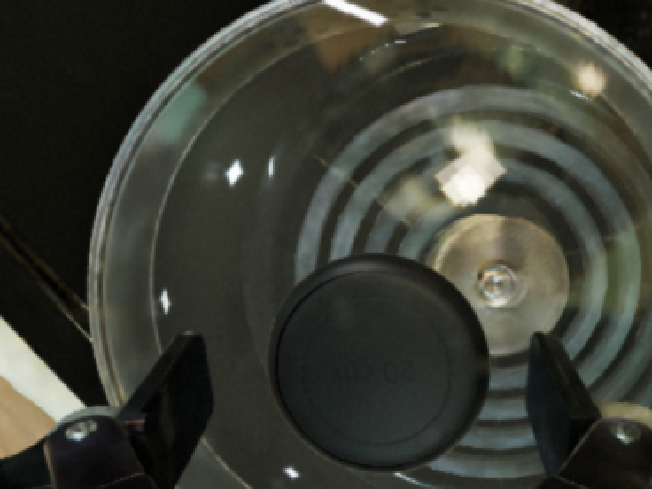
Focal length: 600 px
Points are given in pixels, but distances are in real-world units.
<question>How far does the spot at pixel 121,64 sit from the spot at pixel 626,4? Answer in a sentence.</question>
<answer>The actual distance between the spot at pixel 626,4 and the spot at pixel 121,64 is close to 181mm.</answer>
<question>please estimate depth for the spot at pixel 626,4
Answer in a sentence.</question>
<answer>From the viewpoint of this photo, the spot at pixel 626,4 is 208mm away.</answer>
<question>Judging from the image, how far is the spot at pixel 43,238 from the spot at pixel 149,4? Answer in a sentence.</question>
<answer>Going straight from the spot at pixel 43,238 to the spot at pixel 149,4 covers 94mm.</answer>
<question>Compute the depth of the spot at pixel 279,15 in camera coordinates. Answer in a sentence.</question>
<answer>From the viewpoint of this photo, the spot at pixel 279,15 is 186mm away.</answer>
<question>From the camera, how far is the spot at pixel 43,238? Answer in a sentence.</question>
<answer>The estimated depth of the spot at pixel 43,238 from the camera is 242mm.</answer>
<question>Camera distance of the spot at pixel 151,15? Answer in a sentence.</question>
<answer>The camera sees the spot at pixel 151,15 at a depth of 231mm.</answer>
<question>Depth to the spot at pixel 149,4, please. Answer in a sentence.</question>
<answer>The camera is separated from the spot at pixel 149,4 by 231mm.</answer>
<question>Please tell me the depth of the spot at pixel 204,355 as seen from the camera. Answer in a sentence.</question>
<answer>From the viewpoint of this photo, the spot at pixel 204,355 is 146mm away.</answer>
